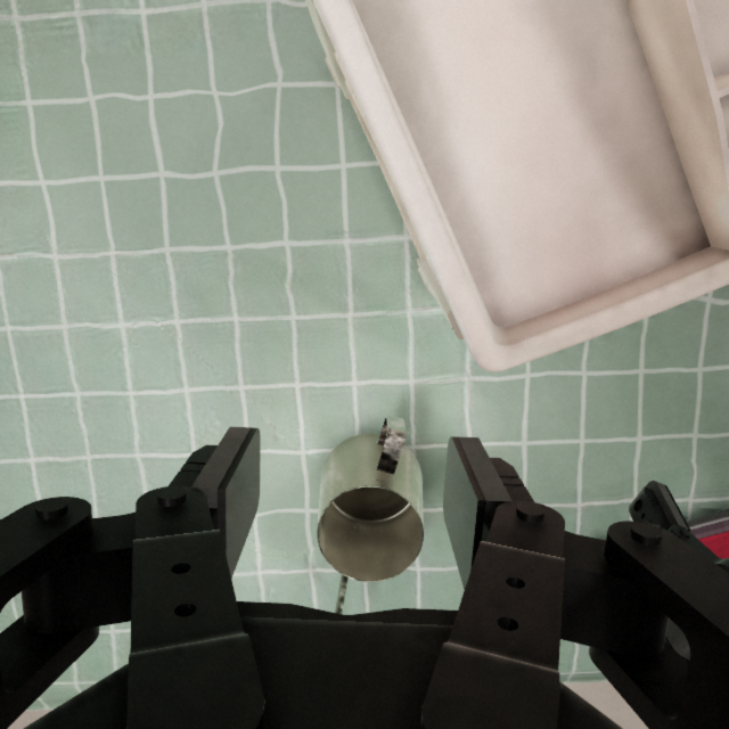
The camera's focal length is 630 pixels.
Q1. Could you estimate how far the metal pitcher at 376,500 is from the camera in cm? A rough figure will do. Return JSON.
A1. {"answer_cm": 45}

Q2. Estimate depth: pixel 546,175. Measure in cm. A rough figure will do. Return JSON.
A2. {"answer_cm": 21}

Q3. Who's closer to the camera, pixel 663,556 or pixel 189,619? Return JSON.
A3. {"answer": "pixel 189,619"}

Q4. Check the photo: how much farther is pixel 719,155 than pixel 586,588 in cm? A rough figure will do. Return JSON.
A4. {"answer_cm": 8}

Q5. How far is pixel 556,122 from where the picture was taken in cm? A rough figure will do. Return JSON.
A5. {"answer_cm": 21}

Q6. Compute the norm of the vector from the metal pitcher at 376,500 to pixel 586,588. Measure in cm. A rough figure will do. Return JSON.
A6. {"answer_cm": 35}

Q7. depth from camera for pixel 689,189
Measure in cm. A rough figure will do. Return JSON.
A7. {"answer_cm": 21}

